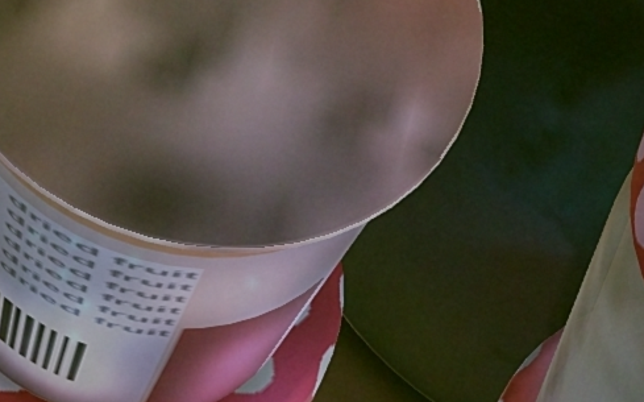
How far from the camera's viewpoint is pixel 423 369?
0.724 metres

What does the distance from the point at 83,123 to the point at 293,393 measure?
0.307ft

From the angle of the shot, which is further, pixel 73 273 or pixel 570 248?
pixel 570 248

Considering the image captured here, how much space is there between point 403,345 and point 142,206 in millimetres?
189

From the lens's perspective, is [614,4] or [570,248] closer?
[614,4]

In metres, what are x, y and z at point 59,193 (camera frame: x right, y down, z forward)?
(-0.037, -0.001, 0.540)

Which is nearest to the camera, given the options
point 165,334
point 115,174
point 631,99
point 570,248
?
point 115,174

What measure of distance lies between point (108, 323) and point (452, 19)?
0.070 metres

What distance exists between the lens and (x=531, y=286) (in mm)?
684

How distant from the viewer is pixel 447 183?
680 millimetres

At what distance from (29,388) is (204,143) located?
0.258 ft

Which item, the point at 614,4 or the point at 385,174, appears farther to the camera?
the point at 614,4

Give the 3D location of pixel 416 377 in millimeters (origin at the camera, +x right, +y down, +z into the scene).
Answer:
(18, 34, 728)

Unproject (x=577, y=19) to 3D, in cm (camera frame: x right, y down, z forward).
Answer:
(4.2, -3.0, 62.2)

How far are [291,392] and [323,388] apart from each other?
0.106 metres

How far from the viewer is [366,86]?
1.838ft

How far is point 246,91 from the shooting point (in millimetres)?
555

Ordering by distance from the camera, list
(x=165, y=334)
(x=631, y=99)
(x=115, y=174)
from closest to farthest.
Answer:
(x=115, y=174) < (x=165, y=334) < (x=631, y=99)

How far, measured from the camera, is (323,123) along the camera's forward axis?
55.5 cm

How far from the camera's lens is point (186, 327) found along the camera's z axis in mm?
578

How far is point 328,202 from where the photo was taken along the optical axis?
549mm

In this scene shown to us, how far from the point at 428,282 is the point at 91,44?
0.537 feet

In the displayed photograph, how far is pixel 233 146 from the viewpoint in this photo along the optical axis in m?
0.550
